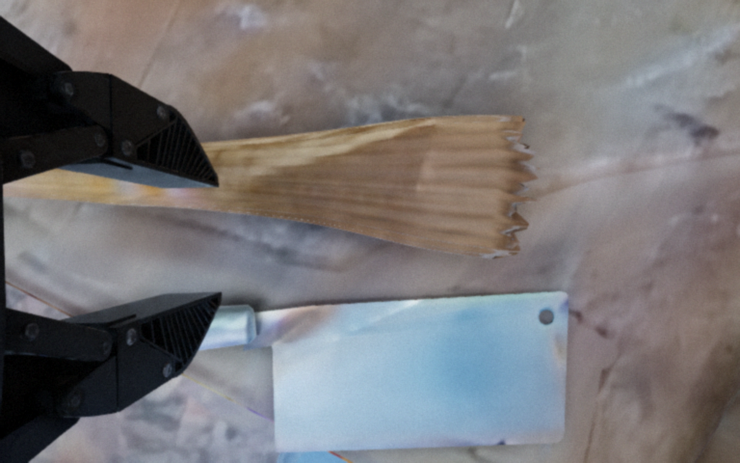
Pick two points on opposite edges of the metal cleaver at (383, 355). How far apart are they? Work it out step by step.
Physical size ≈ 8.8 cm
Endpoints: (382, 302), (387, 448)
Size in pixels = √((387 − 382)² + (448 − 302)²) = 146 px
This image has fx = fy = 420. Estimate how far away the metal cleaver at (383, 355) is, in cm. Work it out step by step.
Depth = focal length × physical size ÷ size in pixels = 420 × 8.8 ÷ 146 = 25.3 cm
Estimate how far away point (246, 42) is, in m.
0.25
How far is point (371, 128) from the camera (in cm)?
21.0
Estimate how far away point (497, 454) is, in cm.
25.5
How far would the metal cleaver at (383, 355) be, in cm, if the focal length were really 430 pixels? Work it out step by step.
Depth = focal length × physical size ÷ size in pixels = 430 × 8.8 ÷ 146 = 25.9 cm
